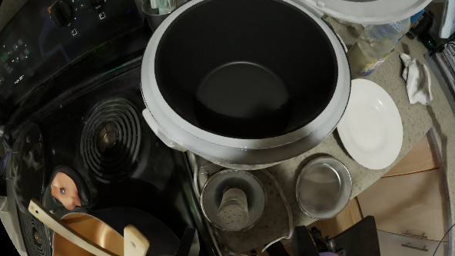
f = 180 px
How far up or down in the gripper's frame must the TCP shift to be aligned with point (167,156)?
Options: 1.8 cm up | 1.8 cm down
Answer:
1.8 cm down
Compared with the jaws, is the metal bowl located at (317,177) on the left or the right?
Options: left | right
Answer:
right
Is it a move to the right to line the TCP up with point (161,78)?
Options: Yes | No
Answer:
No
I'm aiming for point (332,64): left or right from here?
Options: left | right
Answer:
right
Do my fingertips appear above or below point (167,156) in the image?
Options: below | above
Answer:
below
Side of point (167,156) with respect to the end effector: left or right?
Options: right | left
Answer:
left
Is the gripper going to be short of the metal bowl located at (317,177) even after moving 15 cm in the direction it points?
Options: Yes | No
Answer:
Yes
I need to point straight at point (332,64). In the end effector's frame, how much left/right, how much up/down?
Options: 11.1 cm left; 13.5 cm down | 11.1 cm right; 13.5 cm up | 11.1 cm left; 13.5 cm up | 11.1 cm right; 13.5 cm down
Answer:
11.1 cm right; 13.5 cm up
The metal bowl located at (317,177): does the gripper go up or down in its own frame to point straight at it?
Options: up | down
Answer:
down
